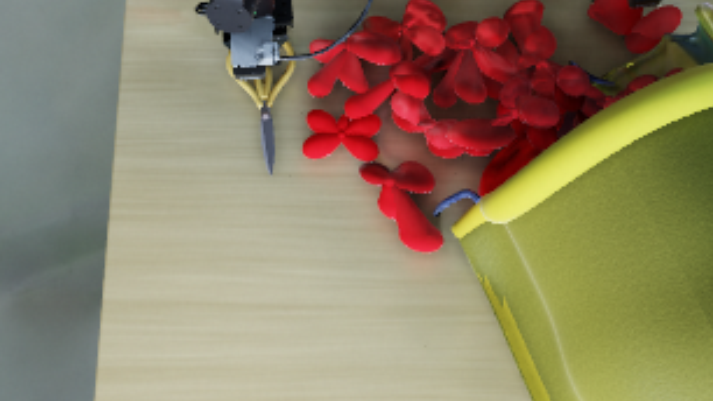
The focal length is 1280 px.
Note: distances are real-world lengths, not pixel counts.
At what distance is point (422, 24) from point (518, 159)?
0.801 ft

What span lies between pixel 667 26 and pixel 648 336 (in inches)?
21.58

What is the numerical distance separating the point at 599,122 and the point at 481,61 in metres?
0.33

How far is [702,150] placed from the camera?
141.8 centimetres

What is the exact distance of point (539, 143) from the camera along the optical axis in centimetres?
162.4

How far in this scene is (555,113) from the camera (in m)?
1.60

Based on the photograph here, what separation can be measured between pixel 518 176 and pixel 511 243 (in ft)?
0.49

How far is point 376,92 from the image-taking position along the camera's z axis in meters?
1.72

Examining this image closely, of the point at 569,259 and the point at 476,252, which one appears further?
the point at 476,252

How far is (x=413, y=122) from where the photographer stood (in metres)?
1.69

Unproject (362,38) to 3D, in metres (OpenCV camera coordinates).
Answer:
(0.008, -0.220, 1.732)

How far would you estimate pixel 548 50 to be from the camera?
1.74 meters

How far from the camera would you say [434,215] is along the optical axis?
1676 millimetres

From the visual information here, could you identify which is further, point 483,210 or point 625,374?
point 483,210

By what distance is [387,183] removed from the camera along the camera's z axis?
1662mm

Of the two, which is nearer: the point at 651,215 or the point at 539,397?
the point at 651,215

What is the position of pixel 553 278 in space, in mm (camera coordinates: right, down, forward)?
(228, 90, 1478)
